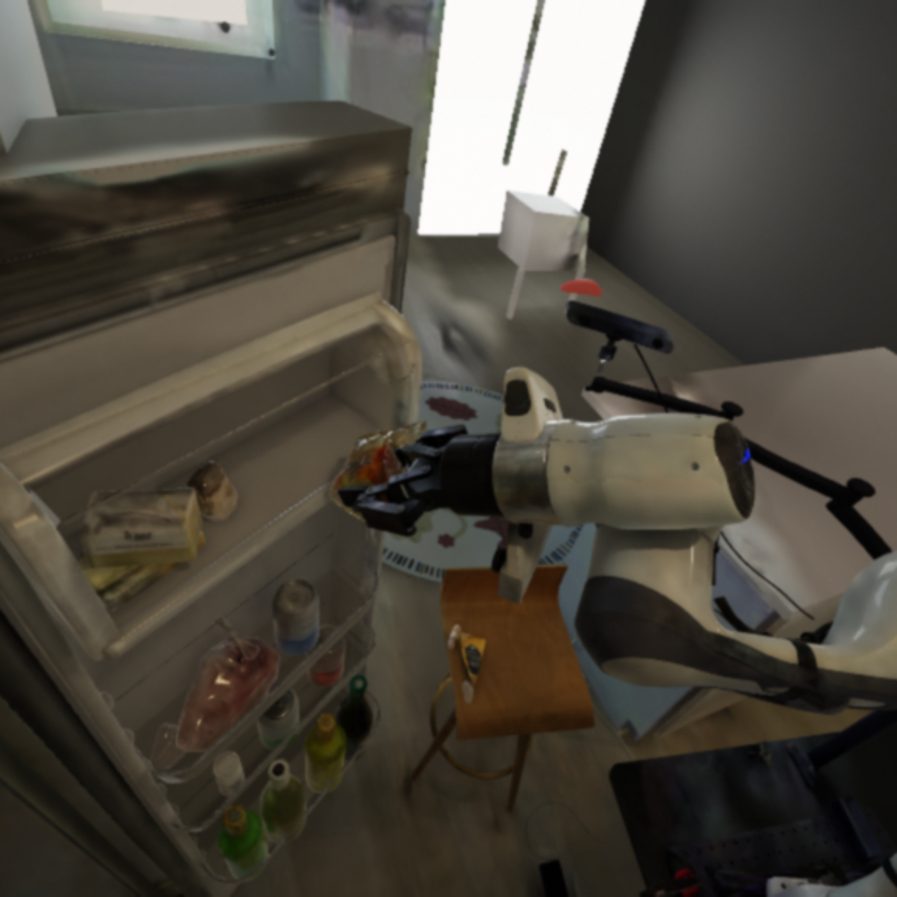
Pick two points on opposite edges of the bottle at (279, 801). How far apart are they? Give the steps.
True size ≈ 7.7 cm
Edge pixels: (260, 801), (305, 801)
Size in the image = 305 - 260 = 45 px
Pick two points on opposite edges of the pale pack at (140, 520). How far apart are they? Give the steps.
True size ≈ 6.2 cm
Edge pixels: (138, 490), (143, 564)
Size in the image = √((143 - 138)² + (564 - 490)²) = 74 px
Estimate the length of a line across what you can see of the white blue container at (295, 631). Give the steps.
True size ≈ 6.5 cm
Edge pixels: (272, 617), (318, 617)
Size in the image = 318 - 272 = 46 px
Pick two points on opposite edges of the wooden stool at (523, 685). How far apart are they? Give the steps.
True size ≈ 36.7 cm
Edge pixels: (447, 674), (589, 696)
Size in the image = √((589 - 447)² + (696 - 674)²) = 144 px
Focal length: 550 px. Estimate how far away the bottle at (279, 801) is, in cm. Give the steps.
Depth = focal length · true size / size in the image = 550 · 7.7 / 45 = 94.1 cm
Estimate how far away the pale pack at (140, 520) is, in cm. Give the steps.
Depth = focal length · true size / size in the image = 550 · 6.2 / 74 = 46.1 cm
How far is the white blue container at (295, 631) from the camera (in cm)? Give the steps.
Depth = focal length · true size / size in the image = 550 · 6.5 / 46 = 77.7 cm
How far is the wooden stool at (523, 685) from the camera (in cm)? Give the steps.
Depth = focal length · true size / size in the image = 550 · 36.7 / 144 = 140.2 cm
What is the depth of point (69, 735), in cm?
54.9
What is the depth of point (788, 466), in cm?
91.9
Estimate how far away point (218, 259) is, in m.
0.428
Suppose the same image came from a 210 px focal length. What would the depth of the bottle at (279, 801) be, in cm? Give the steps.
Depth = focal length · true size / size in the image = 210 · 7.7 / 45 = 35.9 cm
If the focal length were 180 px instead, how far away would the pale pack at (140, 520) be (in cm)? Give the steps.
Depth = focal length · true size / size in the image = 180 · 6.2 / 74 = 15.1 cm
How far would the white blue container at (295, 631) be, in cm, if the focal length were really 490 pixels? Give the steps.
Depth = focal length · true size / size in the image = 490 · 6.5 / 46 = 69.2 cm
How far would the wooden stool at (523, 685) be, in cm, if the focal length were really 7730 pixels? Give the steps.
Depth = focal length · true size / size in the image = 7730 · 36.7 / 144 = 1970.1 cm
